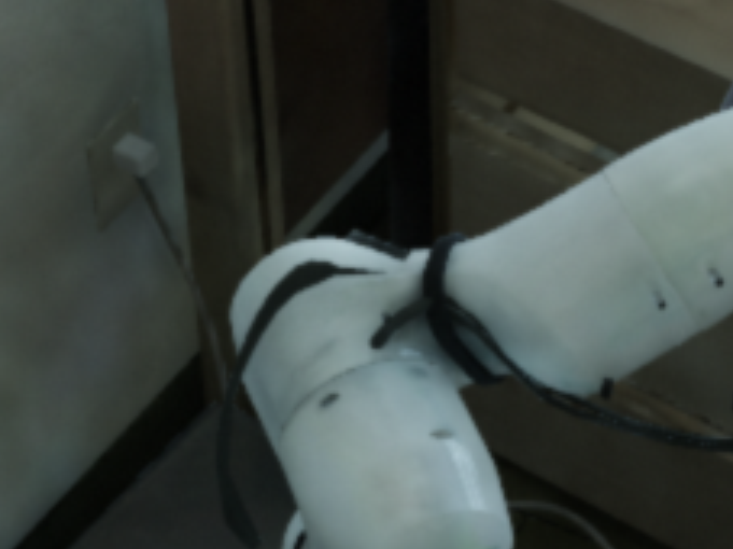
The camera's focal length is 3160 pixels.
Looking through the camera, the surface at (686,130) is about six feet away.
Checking the surface at (134,140) against the surface at (624,308), the one with less depth is the surface at (624,308).
Measured from the camera, the surface at (46,531) is ten feet away.
The surface at (30,211) sits nine feet from the camera.
The segment joining the surface at (624,308) and the surface at (30,211) has a length of four feet.
